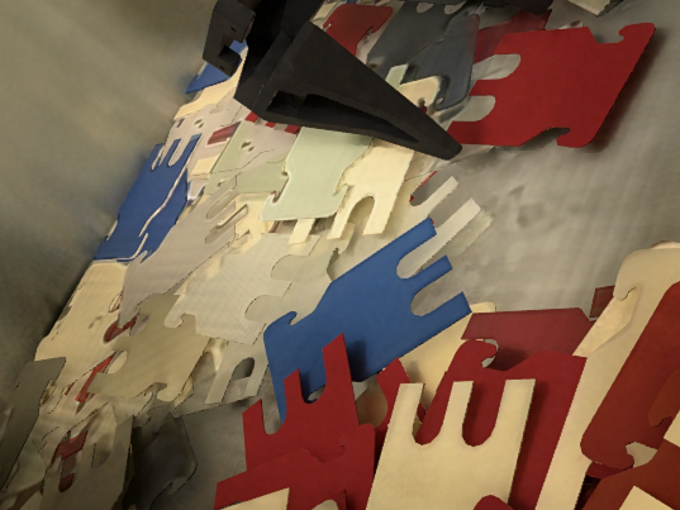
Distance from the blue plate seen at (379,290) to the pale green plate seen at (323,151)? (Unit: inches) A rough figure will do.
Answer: 4 in.
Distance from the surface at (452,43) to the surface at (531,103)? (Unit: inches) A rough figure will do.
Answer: 3 in.
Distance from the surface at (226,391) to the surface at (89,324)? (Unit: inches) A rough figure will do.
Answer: 6 in.
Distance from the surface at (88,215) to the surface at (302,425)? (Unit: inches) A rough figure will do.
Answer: 11 in.
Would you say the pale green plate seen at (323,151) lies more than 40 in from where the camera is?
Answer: No.
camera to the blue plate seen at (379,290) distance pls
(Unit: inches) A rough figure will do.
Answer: 16 in.
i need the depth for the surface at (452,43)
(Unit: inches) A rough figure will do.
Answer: 18 in.
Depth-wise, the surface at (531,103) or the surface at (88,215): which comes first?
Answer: The surface at (531,103).
